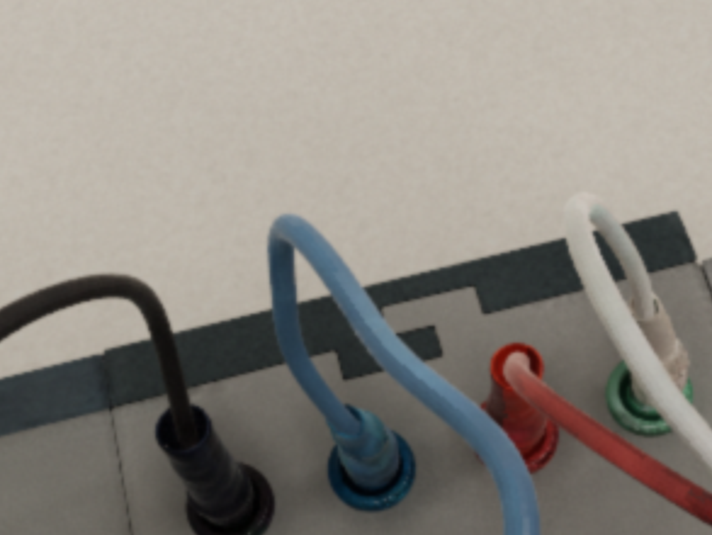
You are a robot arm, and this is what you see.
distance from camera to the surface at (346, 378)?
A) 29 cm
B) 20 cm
B)
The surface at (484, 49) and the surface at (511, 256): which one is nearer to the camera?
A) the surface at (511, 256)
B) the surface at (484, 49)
A)
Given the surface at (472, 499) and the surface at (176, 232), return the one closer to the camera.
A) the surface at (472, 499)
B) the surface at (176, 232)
A)
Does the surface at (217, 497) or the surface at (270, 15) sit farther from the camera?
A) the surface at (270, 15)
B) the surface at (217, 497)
A)
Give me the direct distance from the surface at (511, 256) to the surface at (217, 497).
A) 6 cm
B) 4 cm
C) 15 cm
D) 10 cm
A)
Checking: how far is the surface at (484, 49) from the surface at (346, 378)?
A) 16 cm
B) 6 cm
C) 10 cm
A)
